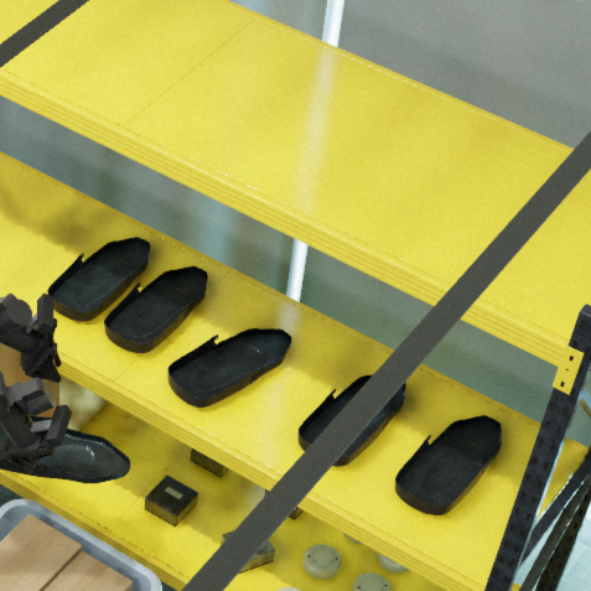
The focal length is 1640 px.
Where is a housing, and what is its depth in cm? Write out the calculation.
Pixel: (445, 483)
Opposite edges: (424, 440), (476, 483)
Apparent size = √((476 - 424)² + (483 - 440)²) = 67 px
Actual size ≈ 15.0 cm
Depth = focal length × actual size / apparent size = 1640 × 15.0 / 67 = 367.2 cm
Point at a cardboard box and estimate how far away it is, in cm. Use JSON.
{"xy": [8, 571], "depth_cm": 362.9}
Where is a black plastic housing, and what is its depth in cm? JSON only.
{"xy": [81, 289], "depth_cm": 388.2}
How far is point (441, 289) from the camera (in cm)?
286.8
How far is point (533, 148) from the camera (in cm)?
312.5
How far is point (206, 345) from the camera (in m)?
3.72
